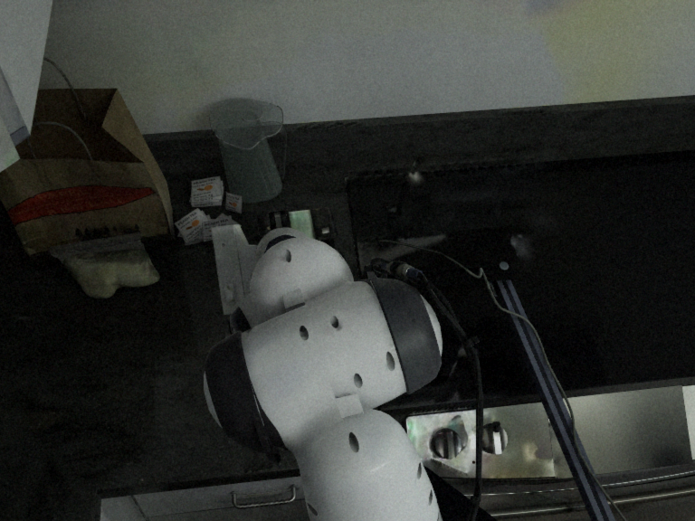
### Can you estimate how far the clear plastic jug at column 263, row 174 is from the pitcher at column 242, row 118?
About 0.11 m apart.

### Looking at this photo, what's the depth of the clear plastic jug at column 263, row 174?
Around 1.53 m.

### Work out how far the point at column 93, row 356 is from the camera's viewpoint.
Roughly 1.41 m from the viewpoint.

